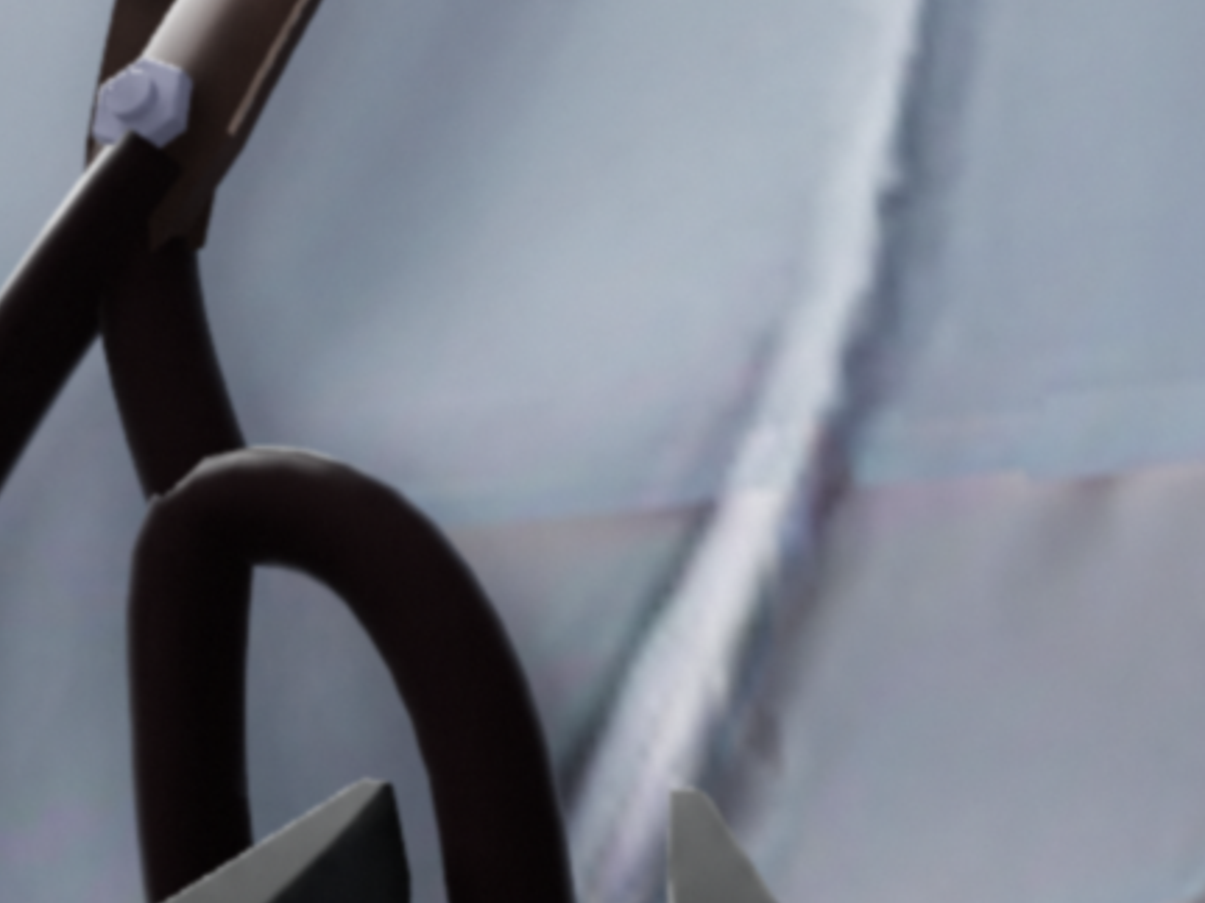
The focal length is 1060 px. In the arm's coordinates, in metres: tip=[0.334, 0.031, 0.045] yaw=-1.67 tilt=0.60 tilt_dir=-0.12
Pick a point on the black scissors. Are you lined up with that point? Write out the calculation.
Black scissors: at (118, 263)
Spot straight below the gripper: (544, 829)
Error right in the image ~ -0.048 m
Error up in the image ~ 0.057 m
Image right, in the arm's axes = (cos(yaw), sin(yaw)) = (cos(-1.67), sin(-1.67)) = (-0.099, -0.995)
Image up, in the arm's axes = (-sin(yaw), cos(yaw)) = (0.995, -0.099)
Move = error right * image right + error up * image up = -0.048 * (-0.099, -0.995) + 0.057 * (0.995, -0.099) = (0.061, 0.042) m
Goal = tip + move = (0.334, 0.031) + (0.061, 0.042) = (0.395, 0.073) m
Length of the move = sqrt(0.061**2 + 0.042**2) = 0.074 m
Lined up (within 0.02 m)? 0.074 >= 0.02, so no
